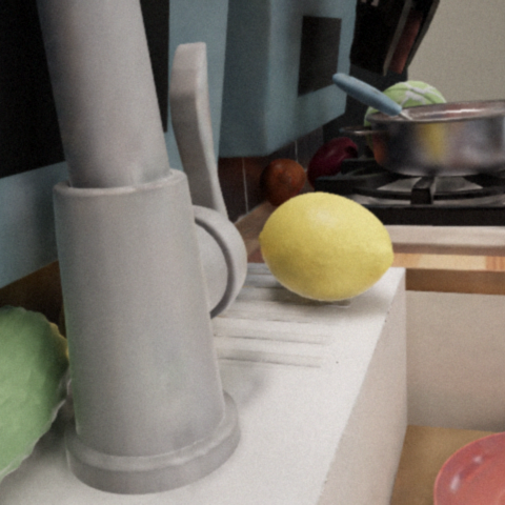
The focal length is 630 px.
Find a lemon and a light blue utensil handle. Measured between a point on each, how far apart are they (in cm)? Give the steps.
Lemon: pixel (323, 266), depth ~ 24.1 cm
Light blue utensil handle: pixel (366, 95), depth ~ 38.2 cm
Offset in the image plane ~ 11.3 cm
Depth offset = 38.2 - 24.1 = 14.1 cm
Straight-line distance = sqrt(offset in the image plane**2 + depth offset**2) = sqrt(11.3**2 + 14.1**2) = 18.1 cm
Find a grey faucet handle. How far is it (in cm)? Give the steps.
Location: (199, 134)
Edges: (180, 44), (231, 302)
Span in pixels = sqrt((231 - 180)**2 + (302 - 44)**2) = 263 px
Physical span ~ 8.1 cm
Depth = focal length * physical span / span in pixels = 630 * 8.1 / 263 = 19.4 cm
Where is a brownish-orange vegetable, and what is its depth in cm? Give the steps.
Location: (287, 172)
Edges: (261, 192), (302, 167)
Span in pixels = sqrt((302 - 261)**2 + (192 - 167)**2) = 48 px
Physical span ~ 3.4 cm
Depth = focal length * physical span / span in pixels = 630 * 3.4 / 48 = 44.6 cm
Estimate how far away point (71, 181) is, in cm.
15.3
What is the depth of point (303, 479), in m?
0.155
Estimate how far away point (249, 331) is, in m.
0.242
